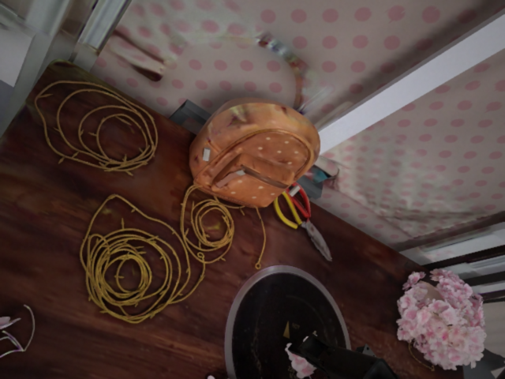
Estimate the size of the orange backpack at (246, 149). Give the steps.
True span ≈ 19.1 cm
Endpoints: (206, 121), (294, 183)
Apparent span = √((294 - 206)² + (183 - 121)²) = 108 px
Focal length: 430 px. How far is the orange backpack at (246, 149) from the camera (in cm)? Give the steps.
Depth = focal length × true span / apparent span = 430 × 19.1 / 108 = 76.0 cm
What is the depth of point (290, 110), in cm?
71.0
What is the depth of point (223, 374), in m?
0.694
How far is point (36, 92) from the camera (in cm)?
67.0
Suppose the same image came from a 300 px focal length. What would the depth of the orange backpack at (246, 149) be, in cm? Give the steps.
Depth = focal length × true span / apparent span = 300 × 19.1 / 108 = 53.1 cm
